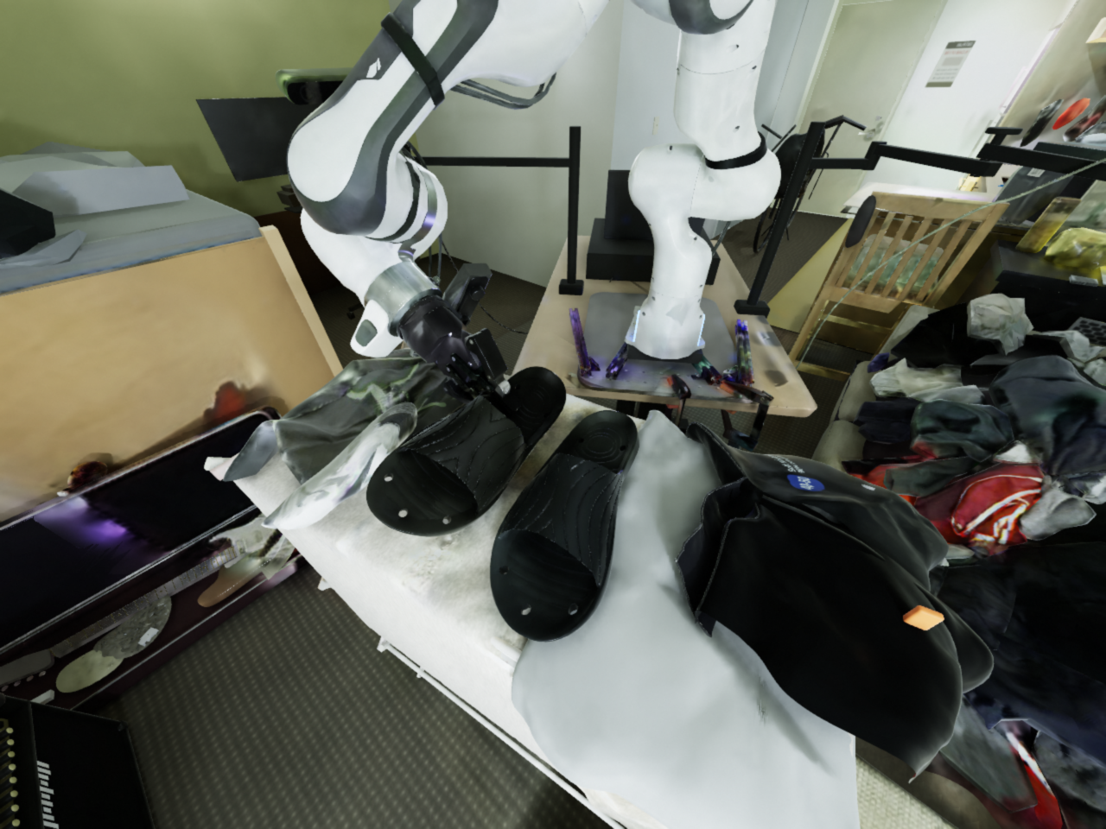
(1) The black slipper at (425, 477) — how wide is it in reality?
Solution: Probably around 10.6 centimetres.
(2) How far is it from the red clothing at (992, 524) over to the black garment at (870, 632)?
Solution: About 94.3 centimetres, straight-line.
